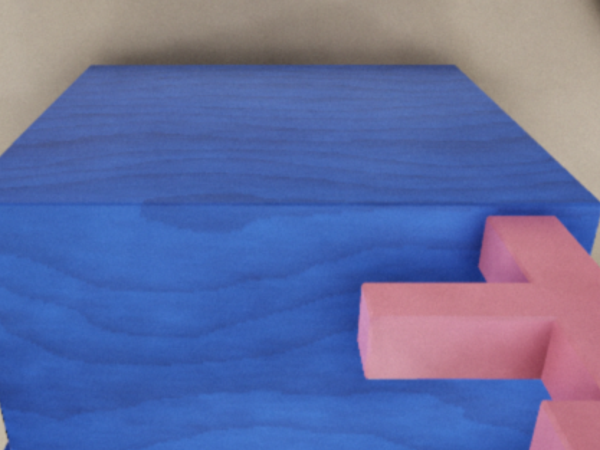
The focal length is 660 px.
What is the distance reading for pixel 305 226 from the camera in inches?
2.99

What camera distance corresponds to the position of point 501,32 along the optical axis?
0.133 meters

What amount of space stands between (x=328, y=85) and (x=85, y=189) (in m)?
0.056

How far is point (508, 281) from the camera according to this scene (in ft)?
0.228

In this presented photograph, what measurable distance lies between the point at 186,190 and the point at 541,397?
0.177 ft

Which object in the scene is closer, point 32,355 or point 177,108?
point 32,355

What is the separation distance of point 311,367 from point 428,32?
0.254 feet

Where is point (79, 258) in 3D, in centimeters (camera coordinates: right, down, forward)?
(-2.6, 0.4, 7.7)

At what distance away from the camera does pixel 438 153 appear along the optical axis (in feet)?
0.294

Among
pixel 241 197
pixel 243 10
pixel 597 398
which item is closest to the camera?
pixel 597 398

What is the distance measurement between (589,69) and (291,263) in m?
0.091

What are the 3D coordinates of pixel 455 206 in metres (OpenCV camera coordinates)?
(0.017, -0.002, 0.076)

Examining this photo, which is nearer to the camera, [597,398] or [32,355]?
[597,398]

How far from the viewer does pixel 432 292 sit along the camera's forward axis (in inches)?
2.43

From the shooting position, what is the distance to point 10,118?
13.6cm

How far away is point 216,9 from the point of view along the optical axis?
0.420ft

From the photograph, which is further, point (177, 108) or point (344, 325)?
point (177, 108)

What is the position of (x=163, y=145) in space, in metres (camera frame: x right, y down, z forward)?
(-0.019, -0.011, 0.090)

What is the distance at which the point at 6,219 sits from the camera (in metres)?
0.074

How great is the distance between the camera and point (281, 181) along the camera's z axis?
80 mm

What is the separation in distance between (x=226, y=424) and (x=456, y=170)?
0.045 meters

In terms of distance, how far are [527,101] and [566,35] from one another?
1.4 cm

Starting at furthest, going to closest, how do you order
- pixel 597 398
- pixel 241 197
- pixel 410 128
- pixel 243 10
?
pixel 243 10
pixel 410 128
pixel 241 197
pixel 597 398
